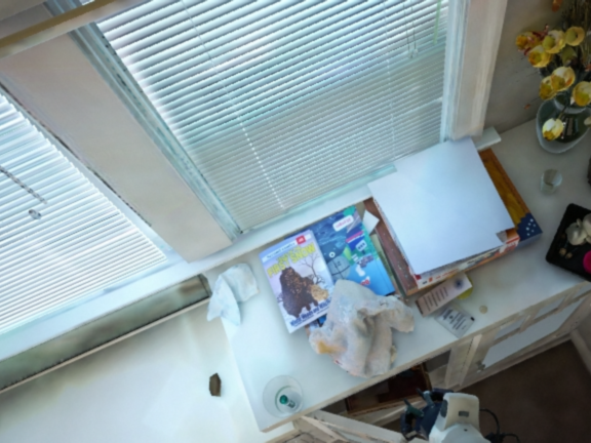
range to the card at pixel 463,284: 1.40 m
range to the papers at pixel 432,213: 1.43 m
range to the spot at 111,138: 1.05 m
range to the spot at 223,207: 1.44 m
